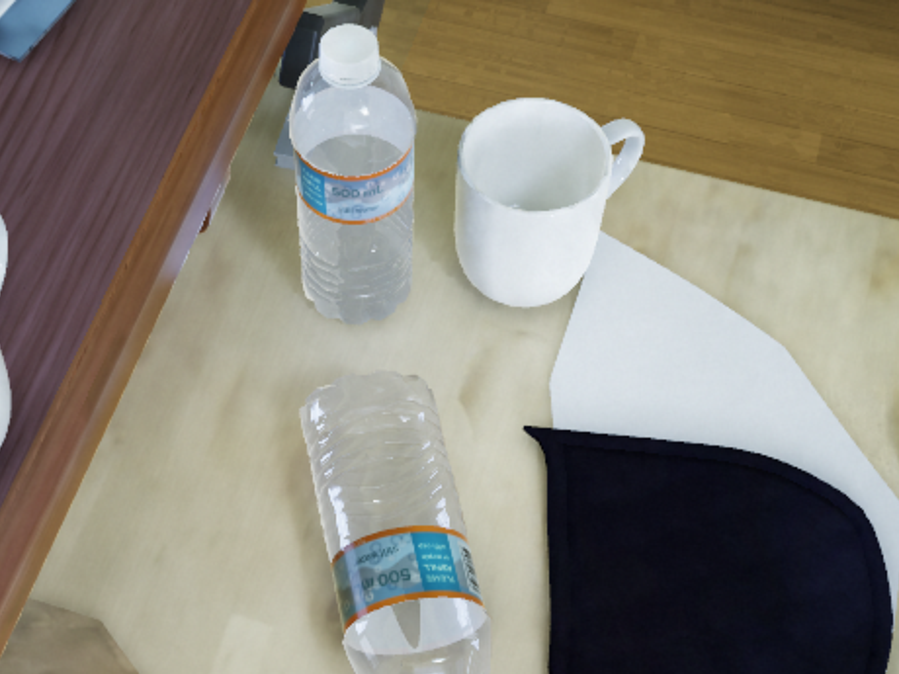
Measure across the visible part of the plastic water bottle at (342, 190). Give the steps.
Actual size ≈ 6.2 cm
Edge pixels: (295, 190), (414, 190)
Apparent size = 414 − 295 = 119 px
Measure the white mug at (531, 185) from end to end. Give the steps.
Actual size ≈ 11.4 cm
Edge pixels: (481, 292), (569, 105)
Apparent size = √((569 − 481)² + (292 − 105)²) = 207 px
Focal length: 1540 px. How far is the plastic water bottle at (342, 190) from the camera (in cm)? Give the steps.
Distance from the camera = focal length × actual size / apparent size = 1540 × 6.2 / 119 = 80.2 cm
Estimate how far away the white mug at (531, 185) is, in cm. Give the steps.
Distance from the camera = focal length × actual size / apparent size = 1540 × 11.4 / 207 = 84.8 cm
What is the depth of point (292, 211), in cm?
92.8
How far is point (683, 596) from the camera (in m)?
0.779
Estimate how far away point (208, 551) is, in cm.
81.1
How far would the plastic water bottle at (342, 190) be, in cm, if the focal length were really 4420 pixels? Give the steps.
Distance from the camera = focal length × actual size / apparent size = 4420 × 6.2 / 119 = 230.3 cm
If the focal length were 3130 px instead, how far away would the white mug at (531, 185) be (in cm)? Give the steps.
Distance from the camera = focal length × actual size / apparent size = 3130 × 11.4 / 207 = 172.4 cm
